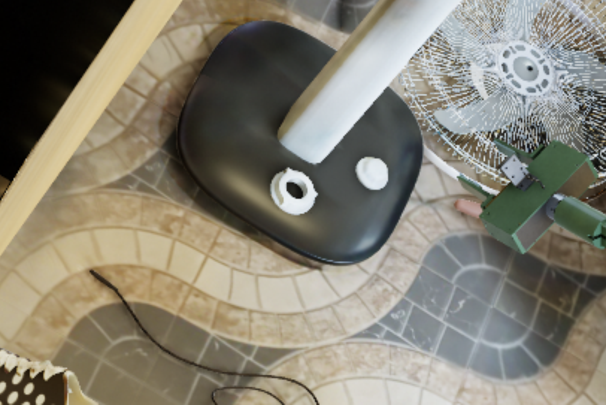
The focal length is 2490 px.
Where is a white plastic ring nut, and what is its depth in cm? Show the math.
Location: (297, 206)
Opposite edges: (276, 175), (310, 209)
Size in the image = sqrt((310 - 276)^2 + (209 - 175)^2) = 48 px
Actual size ≈ 6.7 cm
Distance from the camera = focal length * actual size / size in the image = 2490 * 6.7 / 48 = 347.6 cm
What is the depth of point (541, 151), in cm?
341.7
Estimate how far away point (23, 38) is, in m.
3.101
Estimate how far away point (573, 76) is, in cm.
379.4
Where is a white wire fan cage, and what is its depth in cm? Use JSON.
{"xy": [511, 62], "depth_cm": 372.2}
